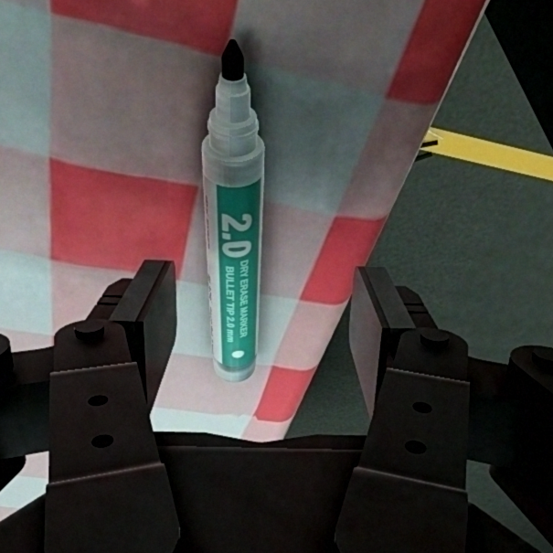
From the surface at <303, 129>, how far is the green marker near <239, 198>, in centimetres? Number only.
2.5

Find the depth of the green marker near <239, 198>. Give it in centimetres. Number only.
16.4

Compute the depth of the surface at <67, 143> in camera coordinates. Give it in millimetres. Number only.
169

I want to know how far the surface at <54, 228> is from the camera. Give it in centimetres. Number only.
19.3

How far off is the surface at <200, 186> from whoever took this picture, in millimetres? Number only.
181

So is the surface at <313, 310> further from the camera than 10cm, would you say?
Yep

